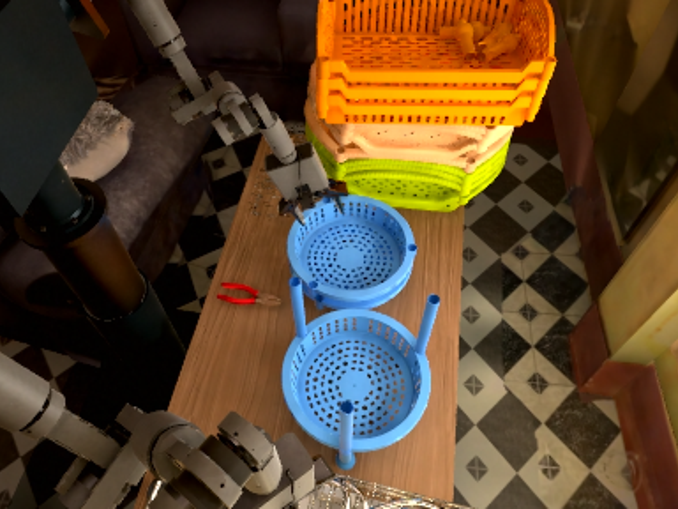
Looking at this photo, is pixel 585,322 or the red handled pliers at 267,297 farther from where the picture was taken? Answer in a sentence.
Given pixel 585,322 and the red handled pliers at 267,297, the farther one from the lens is pixel 585,322.

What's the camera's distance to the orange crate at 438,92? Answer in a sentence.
Along the camera's viewing axis, the orange crate at 438,92 is 42.1 inches out.

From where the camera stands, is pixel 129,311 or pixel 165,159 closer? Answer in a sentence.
Comparing how far pixel 129,311 and pixel 165,159 are from the camera, the nearer is pixel 129,311.

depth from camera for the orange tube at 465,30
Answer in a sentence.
Along the camera's viewing axis, the orange tube at 465,30 is 46.8 inches out.

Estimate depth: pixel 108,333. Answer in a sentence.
Pixel 108,333 has a depth from the camera of 46.9 inches.

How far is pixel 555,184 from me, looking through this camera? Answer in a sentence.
Measured from the camera, pixel 555,184 is 96.6 inches away.

